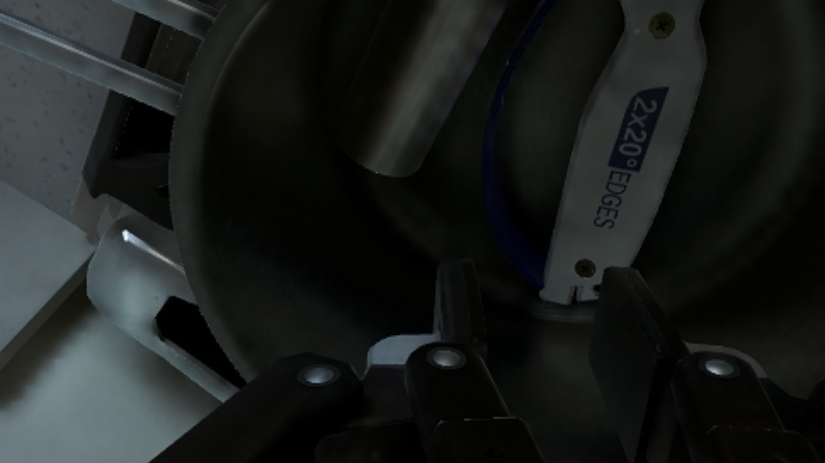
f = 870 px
| the knife sharpener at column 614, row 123 along-axis offset from the jaw tips | 10.3 centimeters. |
| the point at column 625, row 111 along-axis offset from the jaw tips | 10.2 centimeters. |
| the metal cylinder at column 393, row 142 along-axis offset from the jaw tips | 10.4 centimeters. |
| the point at column 812, row 215 along-axis offset from the jaw tips | 8.9 centimeters. |
| required lateral move for the metal cylinder | Left. |
| left or right from the jaws to the knife sharpener | Right. |
| required vertical end effector shift to the knife sharpener, wrist frame | Up 1.2 centimeters. |
| L/R offset from the fingertips to the point at column 812, row 215 | Right 9.7 centimeters. |
